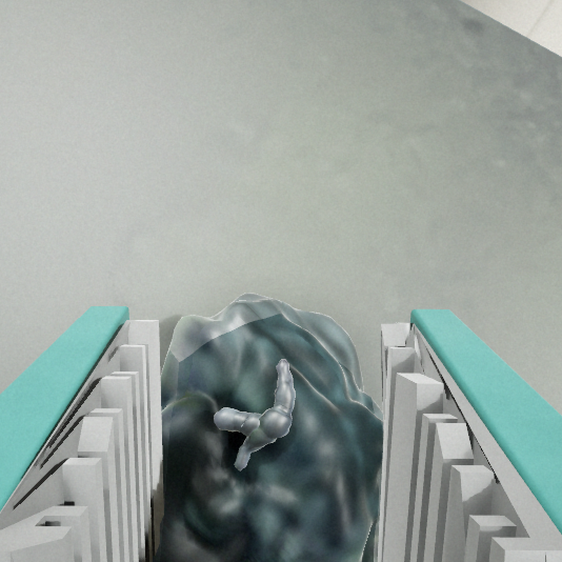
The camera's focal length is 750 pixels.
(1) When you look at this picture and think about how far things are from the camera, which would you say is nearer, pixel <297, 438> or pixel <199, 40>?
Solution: pixel <297, 438>
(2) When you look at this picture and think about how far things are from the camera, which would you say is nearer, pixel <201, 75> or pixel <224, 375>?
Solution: pixel <224, 375>
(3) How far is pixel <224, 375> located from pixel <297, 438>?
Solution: 1.8 cm
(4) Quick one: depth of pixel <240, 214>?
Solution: 18.4 cm
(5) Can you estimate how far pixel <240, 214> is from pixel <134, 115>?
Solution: 3.8 cm
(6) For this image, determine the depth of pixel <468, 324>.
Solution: 17.7 cm
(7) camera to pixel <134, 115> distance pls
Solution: 19.1 cm
